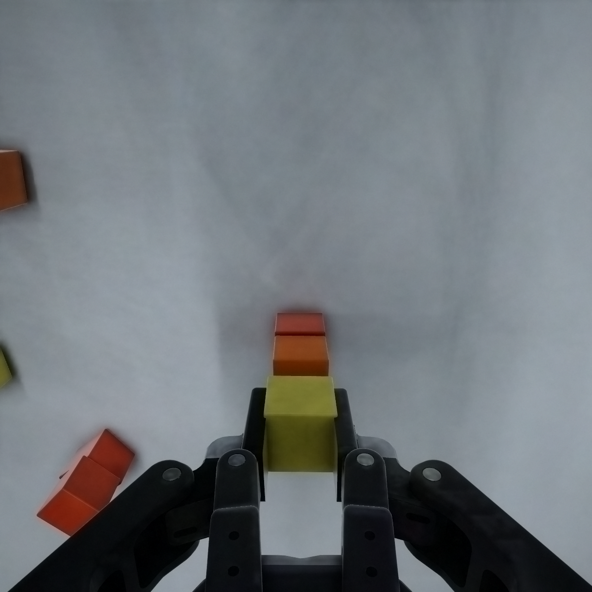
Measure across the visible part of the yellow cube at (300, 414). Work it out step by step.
Actual size ~ 3.5 cm
Edges: (299, 472), (301, 376)
Apparent size = sqrt((301 - 299)**2 + (472 - 376)**2) = 96 px
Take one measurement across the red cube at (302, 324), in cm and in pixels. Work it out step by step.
Actual size ~ 2.5 cm
Edges: (275, 324), (324, 324)
Apparent size = 324 - 275 = 49 px
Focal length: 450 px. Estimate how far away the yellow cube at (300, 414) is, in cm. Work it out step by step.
Distance from the camera = focal length * actual size / apparent size = 450 * 3.5 / 96 = 16.4 cm
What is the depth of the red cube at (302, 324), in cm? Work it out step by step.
Distance from the camera = focal length * actual size / apparent size = 450 * 2.5 / 49 = 23.0 cm
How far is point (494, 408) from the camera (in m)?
0.275
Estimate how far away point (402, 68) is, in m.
0.209
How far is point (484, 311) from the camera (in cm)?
25.2
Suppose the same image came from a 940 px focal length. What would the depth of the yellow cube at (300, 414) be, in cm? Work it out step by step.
Distance from the camera = focal length * actual size / apparent size = 940 * 3.5 / 96 = 34.3 cm
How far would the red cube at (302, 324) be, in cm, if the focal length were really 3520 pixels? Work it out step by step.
Distance from the camera = focal length * actual size / apparent size = 3520 * 2.5 / 49 = 179.6 cm
